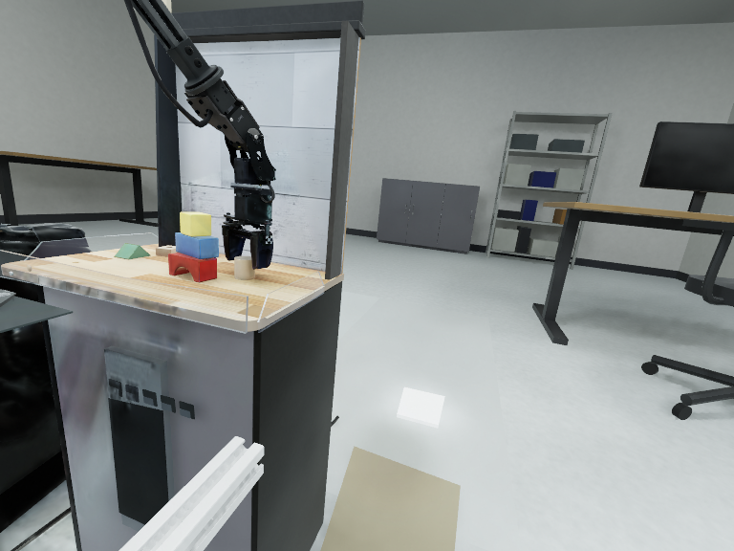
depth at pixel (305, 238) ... 57 cm
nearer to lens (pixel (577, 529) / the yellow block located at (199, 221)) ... the yellow block located at (199, 221)
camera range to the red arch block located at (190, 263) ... 44 cm
